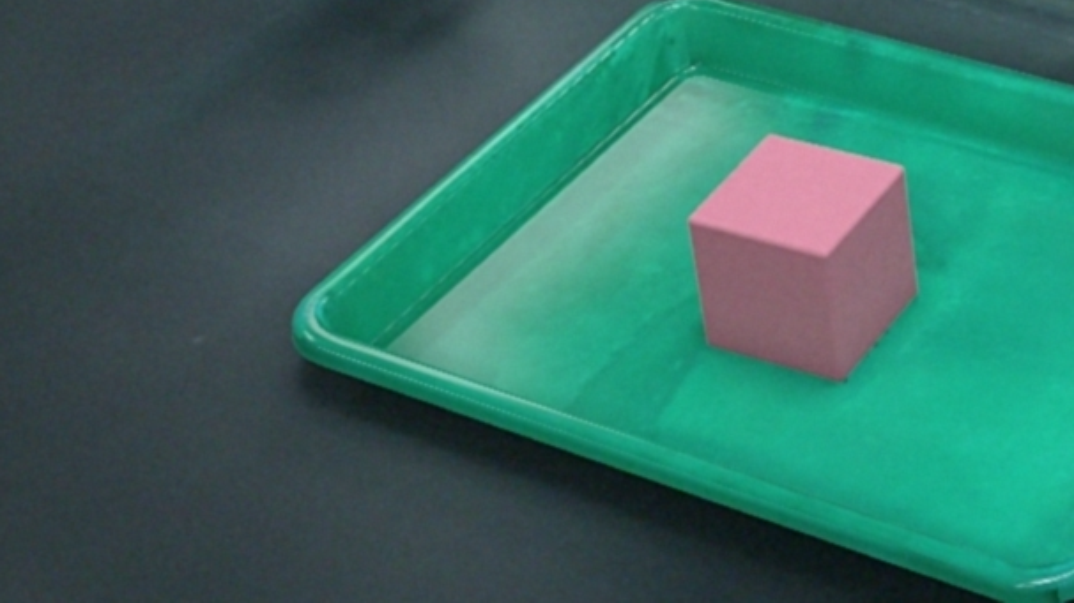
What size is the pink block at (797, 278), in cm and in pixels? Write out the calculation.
Physical size ≈ 8.1 cm
Edges: (776, 363), (830, 148)
Size in the image = √((830 - 776)² + (363 - 148)²) = 222 px
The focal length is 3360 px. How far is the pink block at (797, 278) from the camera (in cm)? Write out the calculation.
Depth = focal length · physical size / size in the image = 3360 · 8.1 / 222 = 122.6 cm
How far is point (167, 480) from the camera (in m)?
1.21
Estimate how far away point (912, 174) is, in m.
1.33
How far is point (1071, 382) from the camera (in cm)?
120.8
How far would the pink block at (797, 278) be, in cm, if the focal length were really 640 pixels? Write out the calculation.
Depth = focal length · physical size / size in the image = 640 · 8.1 / 222 = 23.4 cm
